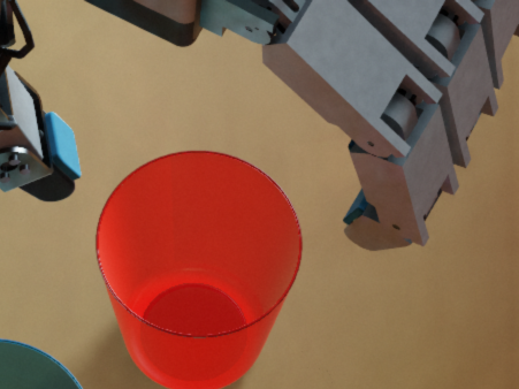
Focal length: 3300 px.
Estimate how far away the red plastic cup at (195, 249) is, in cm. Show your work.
Physical span ~ 9.4 cm
Edge pixels: (140, 369), (239, 158)
Span in the image = sqrt((239 - 140)**2 + (369 - 158)**2) = 233 px
Depth = focal length * physical span / span in the image = 3300 * 9.4 / 233 = 133.1 cm
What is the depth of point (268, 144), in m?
1.352
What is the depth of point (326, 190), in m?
1.343
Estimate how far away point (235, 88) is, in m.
1.363
